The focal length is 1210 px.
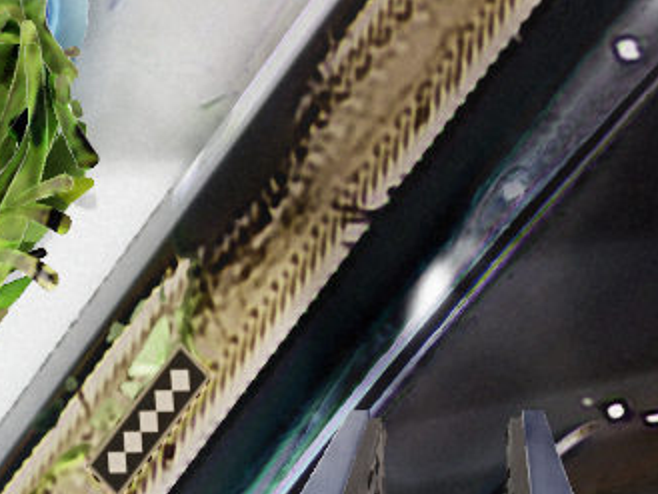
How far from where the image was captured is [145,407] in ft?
1.214

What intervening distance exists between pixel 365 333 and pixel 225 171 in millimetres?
77

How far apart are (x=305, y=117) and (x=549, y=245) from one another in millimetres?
85

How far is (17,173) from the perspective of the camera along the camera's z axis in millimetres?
345

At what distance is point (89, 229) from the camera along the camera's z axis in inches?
16.84

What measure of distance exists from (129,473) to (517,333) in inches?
4.82

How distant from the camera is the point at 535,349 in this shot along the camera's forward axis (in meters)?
0.338

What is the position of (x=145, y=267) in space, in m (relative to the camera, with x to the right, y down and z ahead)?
(-0.056, 0.006, 0.387)

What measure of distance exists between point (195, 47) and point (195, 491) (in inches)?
5.93

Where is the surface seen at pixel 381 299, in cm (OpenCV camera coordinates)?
(1.4, 1.4, 33.2)

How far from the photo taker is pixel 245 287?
14.17 inches

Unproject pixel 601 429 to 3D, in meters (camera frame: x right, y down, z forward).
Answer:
(0.080, 0.054, 0.352)

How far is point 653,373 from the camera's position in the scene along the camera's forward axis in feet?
1.146

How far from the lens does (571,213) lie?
12.84 inches

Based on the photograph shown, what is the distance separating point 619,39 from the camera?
1.041ft

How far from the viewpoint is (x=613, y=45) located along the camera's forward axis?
12.50 inches
